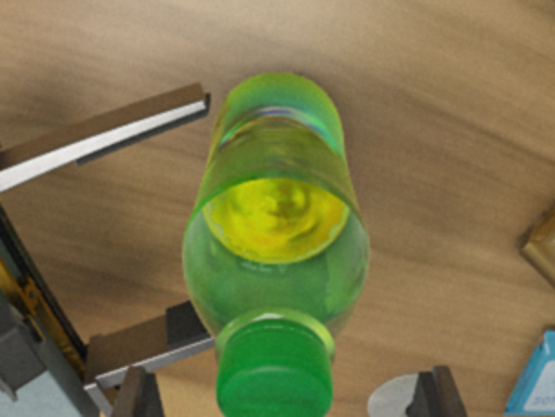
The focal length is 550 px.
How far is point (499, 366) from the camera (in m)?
0.40
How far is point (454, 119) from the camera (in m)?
0.29
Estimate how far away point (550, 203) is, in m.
0.32
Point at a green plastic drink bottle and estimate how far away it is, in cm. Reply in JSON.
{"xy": [266, 148], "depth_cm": 18.5}
